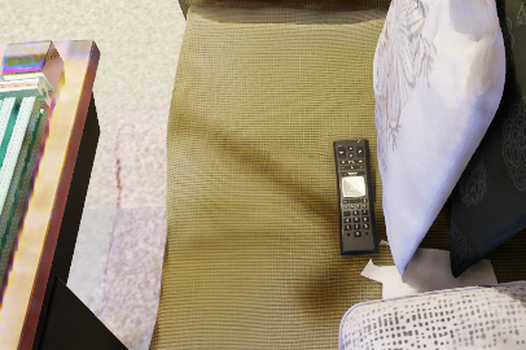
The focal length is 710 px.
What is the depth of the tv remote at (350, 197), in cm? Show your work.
True size ≈ 5.1 cm
Opposite edges: (338, 198), (372, 196)
Size in pixels = √((372 - 338)² + (198 - 196)²) = 34 px
Depth = focal length · true size / size in pixels = 710 · 5.1 / 34 = 106.5 cm
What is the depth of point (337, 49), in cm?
123.9
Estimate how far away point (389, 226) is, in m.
0.971
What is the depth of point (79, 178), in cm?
84.6
